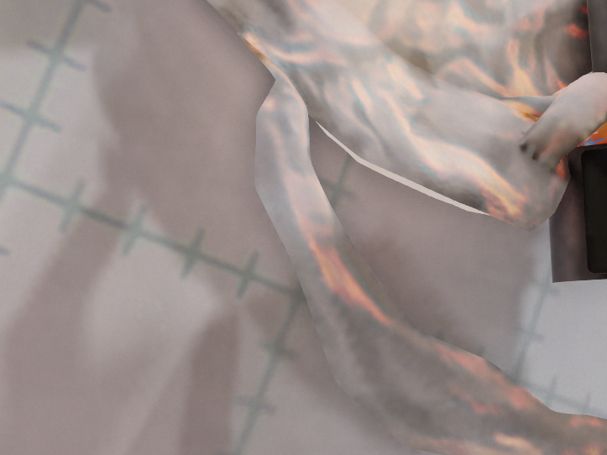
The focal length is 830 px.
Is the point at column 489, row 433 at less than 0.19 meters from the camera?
yes

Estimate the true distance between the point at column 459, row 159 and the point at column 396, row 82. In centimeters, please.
1.8 centimeters

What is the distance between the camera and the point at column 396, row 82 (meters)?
0.134 meters

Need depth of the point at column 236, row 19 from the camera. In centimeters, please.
12.0 centimeters

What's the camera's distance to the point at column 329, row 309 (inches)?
3.9 inches

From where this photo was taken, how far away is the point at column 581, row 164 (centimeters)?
13.5 centimeters

